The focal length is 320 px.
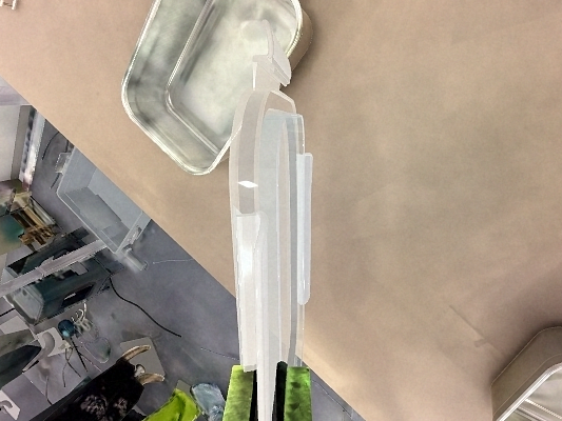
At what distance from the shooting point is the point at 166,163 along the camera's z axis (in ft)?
1.31

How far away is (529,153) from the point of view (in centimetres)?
25.3

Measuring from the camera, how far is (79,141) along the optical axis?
1.468ft

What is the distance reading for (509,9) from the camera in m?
0.23

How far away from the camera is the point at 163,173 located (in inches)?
15.99

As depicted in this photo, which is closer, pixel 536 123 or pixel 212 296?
pixel 536 123

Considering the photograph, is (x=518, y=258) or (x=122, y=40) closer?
(x=518, y=258)

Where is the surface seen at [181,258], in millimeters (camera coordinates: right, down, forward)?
(-541, 262, 1726)

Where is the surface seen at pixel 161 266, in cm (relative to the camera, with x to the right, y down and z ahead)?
(-68.2, 32.3, 181.0)

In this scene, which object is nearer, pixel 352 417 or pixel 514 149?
pixel 514 149

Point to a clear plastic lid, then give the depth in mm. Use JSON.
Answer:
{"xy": [276, 184], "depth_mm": 99}

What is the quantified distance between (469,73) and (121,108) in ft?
1.25

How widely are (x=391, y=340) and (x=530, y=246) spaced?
16.9 cm

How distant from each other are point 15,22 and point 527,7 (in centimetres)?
57.5

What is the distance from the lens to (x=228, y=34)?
0.31 meters

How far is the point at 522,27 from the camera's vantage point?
0.757 ft

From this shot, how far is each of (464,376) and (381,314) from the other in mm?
105

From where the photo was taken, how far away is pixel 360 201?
31.9cm
